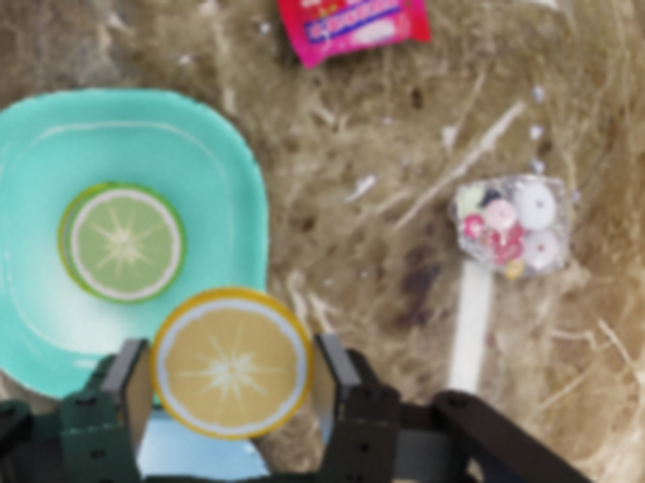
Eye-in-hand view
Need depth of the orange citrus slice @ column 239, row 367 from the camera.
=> The camera is 14.8 cm from the orange citrus slice @ column 239, row 367.
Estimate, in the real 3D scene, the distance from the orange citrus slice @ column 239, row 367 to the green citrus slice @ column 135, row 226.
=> Estimated: 7.9 cm.
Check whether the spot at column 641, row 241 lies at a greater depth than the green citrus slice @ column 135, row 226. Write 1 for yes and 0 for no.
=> 1
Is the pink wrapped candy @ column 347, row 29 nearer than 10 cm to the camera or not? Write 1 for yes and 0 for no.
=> 0
